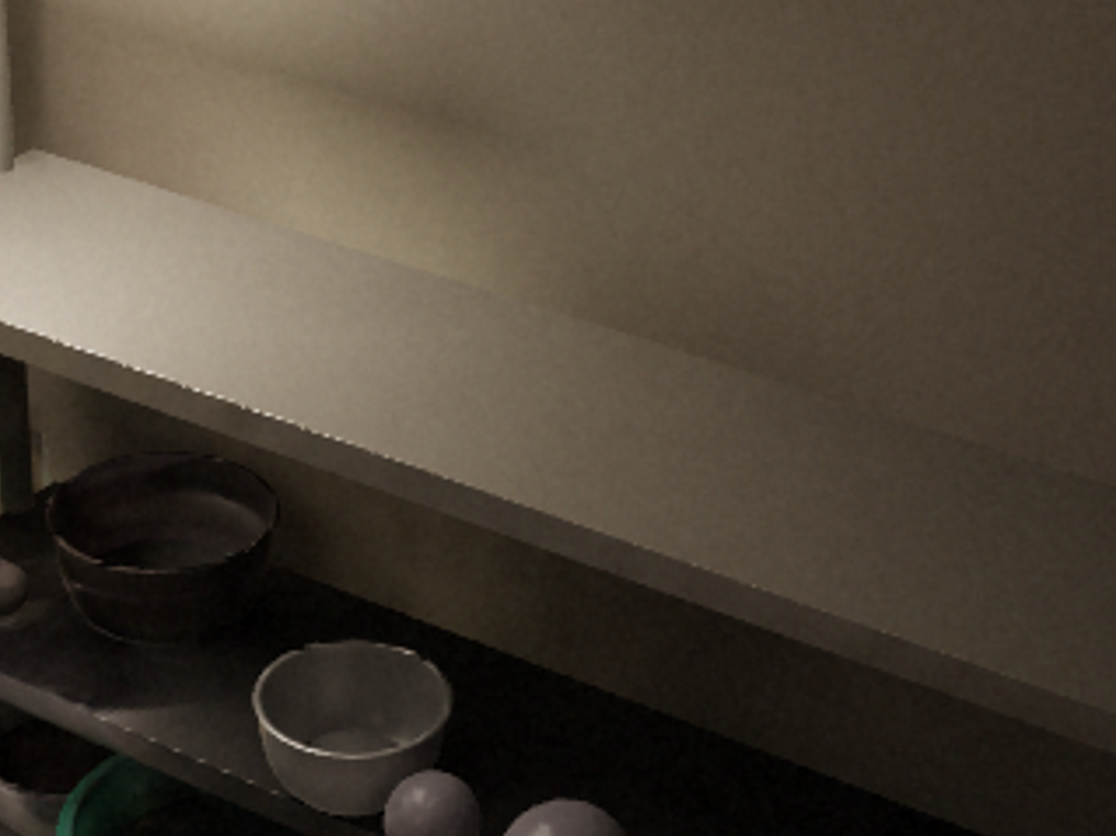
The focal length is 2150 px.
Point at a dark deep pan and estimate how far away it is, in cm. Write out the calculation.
Location: (131, 613)
Edge pixels: (56, 547), (272, 547)
Size in pixels = 272 - 56 = 216 px
Actual size ≈ 24.5 cm
Depth = focal length × actual size / size in pixels = 2150 × 24.5 / 216 = 243.9 cm
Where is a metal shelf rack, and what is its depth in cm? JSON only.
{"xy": [1058, 624], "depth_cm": 186.6}
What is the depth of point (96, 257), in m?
2.327
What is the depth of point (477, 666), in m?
2.528
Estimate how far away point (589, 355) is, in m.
2.225
